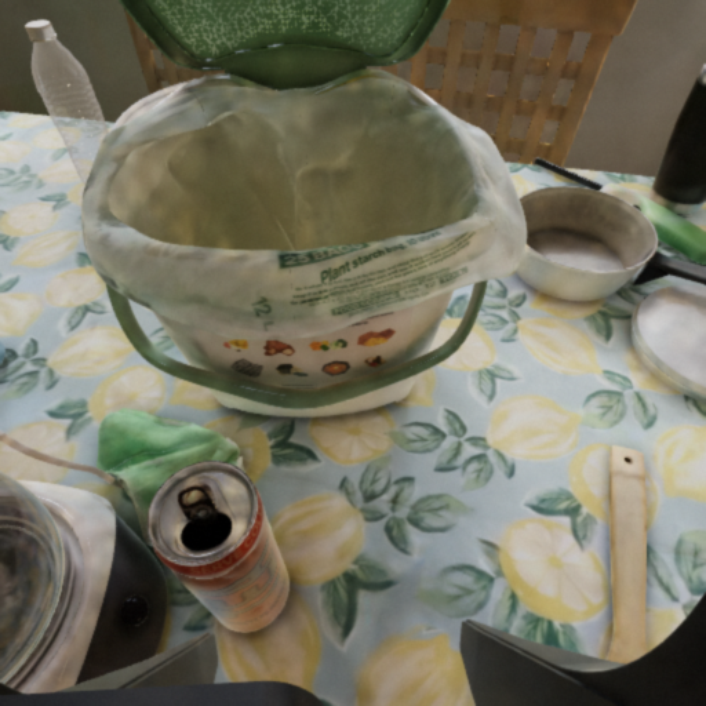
does the camera sit more than 79 centimetres from the saucepan at 582,266
no
Under 1.5 centimetres from the camera, the spot at 266,697?
no
The orange can at 244,586 is less than 70 centimetres from camera, true?
yes
Which is nearer to the camera, would you say: the clear plastic bottle at 62,102 or the bin liner bag at 196,206?
the bin liner bag
